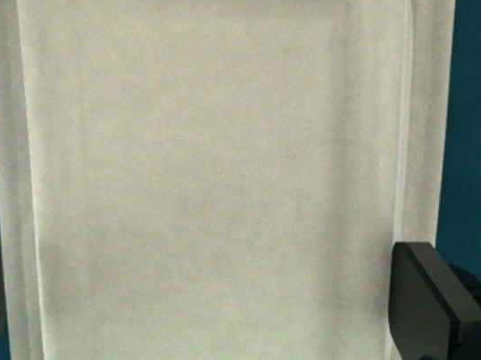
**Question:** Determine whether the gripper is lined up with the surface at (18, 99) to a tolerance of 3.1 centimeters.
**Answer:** nope

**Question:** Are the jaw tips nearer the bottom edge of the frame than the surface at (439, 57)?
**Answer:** yep

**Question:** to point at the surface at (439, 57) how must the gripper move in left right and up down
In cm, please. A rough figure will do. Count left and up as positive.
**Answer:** [-6, 4]

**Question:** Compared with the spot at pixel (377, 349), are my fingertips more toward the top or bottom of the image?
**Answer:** top

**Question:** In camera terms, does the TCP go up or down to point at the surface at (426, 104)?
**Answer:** up

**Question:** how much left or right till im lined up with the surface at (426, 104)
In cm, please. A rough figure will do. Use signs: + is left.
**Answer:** -6

